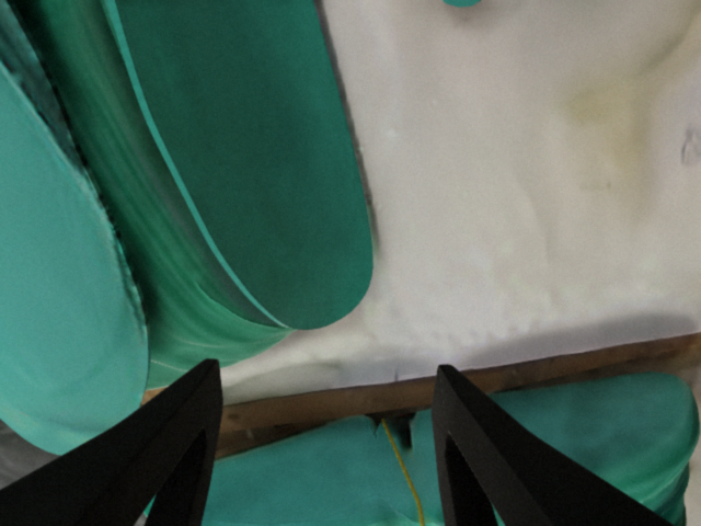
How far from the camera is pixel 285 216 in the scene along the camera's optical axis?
15.8cm

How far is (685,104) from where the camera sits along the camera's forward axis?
169mm

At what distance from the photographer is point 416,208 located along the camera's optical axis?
0.623 ft

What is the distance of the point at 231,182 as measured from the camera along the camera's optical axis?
0.139 m

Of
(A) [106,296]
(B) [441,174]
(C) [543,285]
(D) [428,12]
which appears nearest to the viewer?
(A) [106,296]

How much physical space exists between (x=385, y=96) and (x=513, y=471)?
0.131m

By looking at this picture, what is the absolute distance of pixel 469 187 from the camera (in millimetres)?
186

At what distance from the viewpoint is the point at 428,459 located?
0.222 metres

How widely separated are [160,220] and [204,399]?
61 millimetres

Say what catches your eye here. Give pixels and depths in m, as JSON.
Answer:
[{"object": "brown cardboard sheet", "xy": [386, 395], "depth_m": 0.239}]

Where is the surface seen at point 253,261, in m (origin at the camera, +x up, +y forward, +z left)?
(0.000, 0.143, 0.027)

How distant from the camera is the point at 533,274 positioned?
0.664 ft

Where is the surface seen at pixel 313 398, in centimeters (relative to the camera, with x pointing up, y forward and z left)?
(-6.3, 23.9, 1.7)

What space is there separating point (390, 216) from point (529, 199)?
0.051 meters

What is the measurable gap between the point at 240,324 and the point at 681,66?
165 millimetres

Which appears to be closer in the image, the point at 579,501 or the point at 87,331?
the point at 579,501

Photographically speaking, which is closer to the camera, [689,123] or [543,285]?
[689,123]

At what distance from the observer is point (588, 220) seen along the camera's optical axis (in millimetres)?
190
